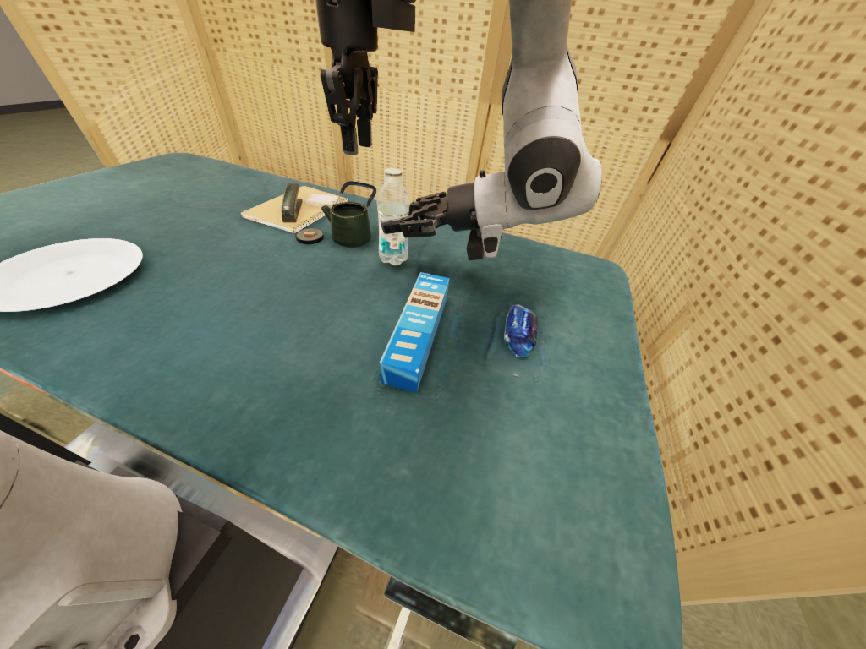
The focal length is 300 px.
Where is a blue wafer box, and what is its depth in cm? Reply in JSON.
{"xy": [408, 373], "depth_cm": 37.2}
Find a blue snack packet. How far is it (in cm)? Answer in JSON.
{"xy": [517, 327], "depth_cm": 47.2}
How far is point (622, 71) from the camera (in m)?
0.659
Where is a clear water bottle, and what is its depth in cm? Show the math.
Location: (391, 204)
Endpoints: (392, 185), (392, 265)
Span in the image = 265 - 185 = 80 px
True span ≈ 14.5 cm
Distance from the camera = focal length × true span / span in the image = 300 × 14.5 / 80 = 54.4 cm
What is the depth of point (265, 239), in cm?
63.9
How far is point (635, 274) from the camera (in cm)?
74.1
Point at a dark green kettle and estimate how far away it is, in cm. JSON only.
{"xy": [353, 222], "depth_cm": 60.9}
